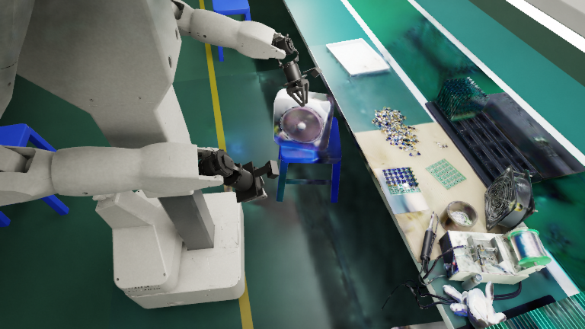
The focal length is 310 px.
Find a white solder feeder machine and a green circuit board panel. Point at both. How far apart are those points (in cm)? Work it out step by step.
White solder feeder machine: at (490, 256), depth ≈ 84.0 cm
Green circuit board panel: at (442, 161), depth ≈ 115.6 cm
Difference in the image plane ≈ 26.4 cm
Depth difference = 115.6 - 84.0 = 31.6 cm
Straight-line distance = √(difference in the image plane² + depth difference²) = √(26.4² + 31.6²) = 41.2 cm
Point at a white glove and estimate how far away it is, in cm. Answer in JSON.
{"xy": [482, 320], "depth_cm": 77.4}
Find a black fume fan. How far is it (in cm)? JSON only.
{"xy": [501, 202], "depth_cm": 92.8}
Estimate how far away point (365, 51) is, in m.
1.62
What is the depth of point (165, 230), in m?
1.31
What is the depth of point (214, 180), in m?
0.71
